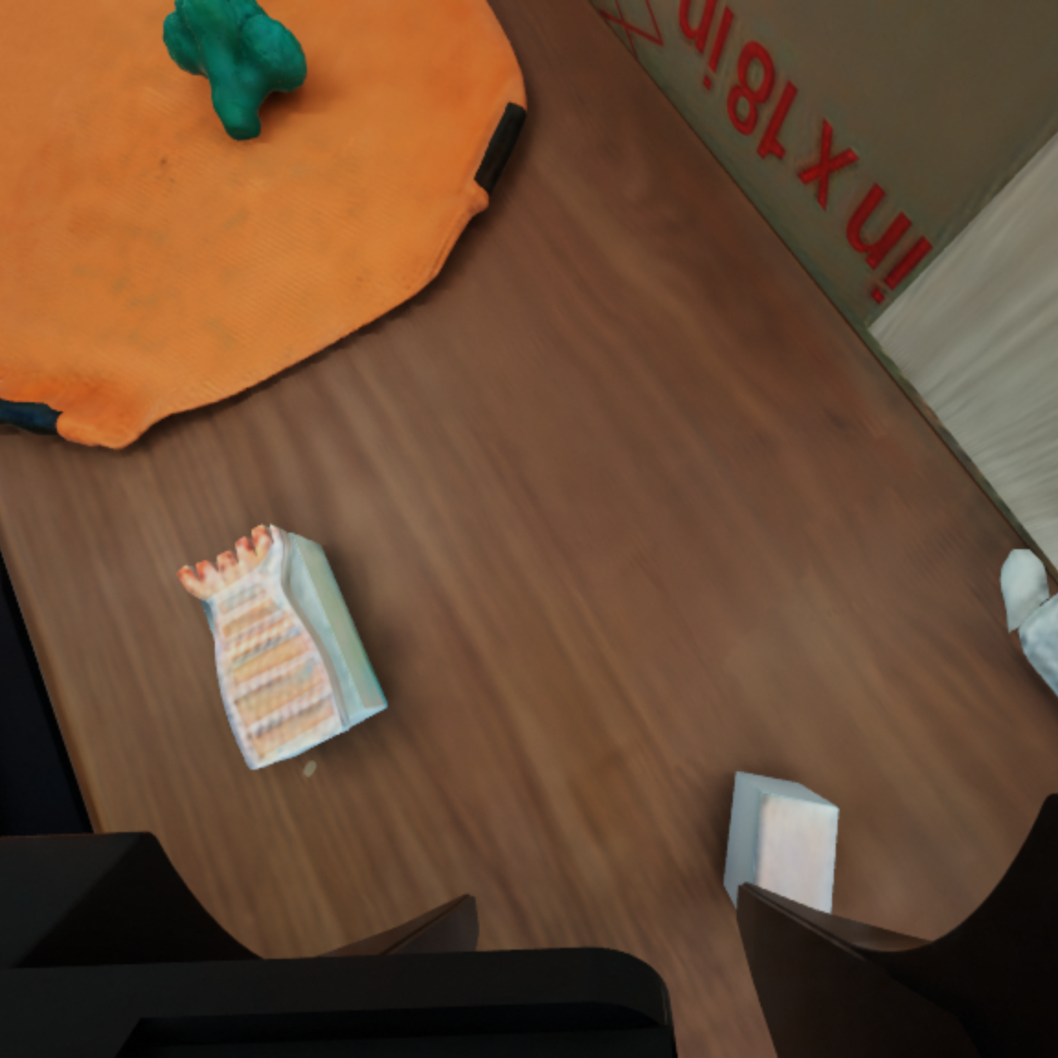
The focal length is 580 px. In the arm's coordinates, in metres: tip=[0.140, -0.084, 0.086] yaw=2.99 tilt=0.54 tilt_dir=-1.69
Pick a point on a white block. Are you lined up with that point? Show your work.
White block: pixel (292, 675)
Spot straight below the gripper: (607, 837)
Offset right in the picture ≈ -0.096 m
Offset up in the picture ≈ 0.057 m
Picture right, in the arm's axes = (cos(yaw), sin(yaw)) = (cos(2.99), sin(2.99)) = (-0.989, 0.151)
Picture up, in the arm's axes = (-sin(yaw), cos(yaw)) = (-0.151, -0.989)
Move = offset right × picture right + offset up × picture up = -0.096 × (-0.989, 0.151) + 0.057 × (-0.151, -0.989) = (0.086, -0.071) m
Goal = tip + move = (0.140, -0.084) + (0.086, -0.071) = (0.226, -0.155) m
Length of the move = √(0.086² + (-0.071)²) = 0.112 m
Lined up (within 0.02 m)? 0.112 ≥ 0.02, so no
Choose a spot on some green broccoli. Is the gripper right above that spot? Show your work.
Green broccoli: pixel (217, 41)
Spot straight below the gripper: (607, 837)
Offset right in the picture ≈ -0.146 m
Offset up in the picture ≈ 0.312 m
Picture right, in the arm's axes = (cos(yaw), sin(yaw)) = (cos(2.99), sin(2.99)) = (-0.989, 0.151)
Picture up, in the arm's axes = (-sin(yaw), cos(yaw)) = (-0.151, -0.989)
Move = offset right × picture right + offset up × picture up = -0.146 × (-0.989, 0.151) + 0.312 × (-0.151, -0.989) = (0.097, -0.331) m
Goal = tip + move = (0.140, -0.084) + (0.097, -0.331) = (0.237, -0.415) m
Length of the move = √(0.097² + (-0.331)²) = 0.345 m
Lined up (within 0.02 m)? 0.345 ≥ 0.02, so no
